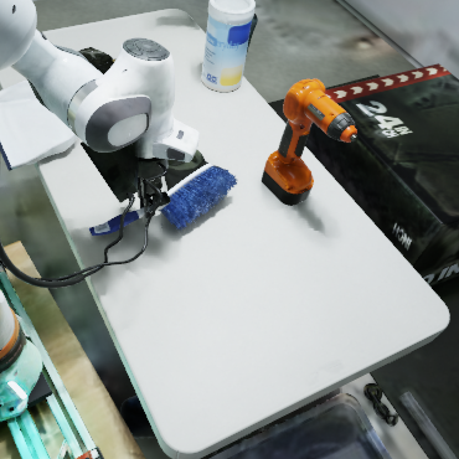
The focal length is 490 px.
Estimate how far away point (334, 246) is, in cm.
102.3
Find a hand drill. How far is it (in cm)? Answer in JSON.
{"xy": [326, 115], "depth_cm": 88.0}
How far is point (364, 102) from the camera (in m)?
1.934
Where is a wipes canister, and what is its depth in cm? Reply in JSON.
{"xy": [223, 66], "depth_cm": 122.8}
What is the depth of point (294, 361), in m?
0.867
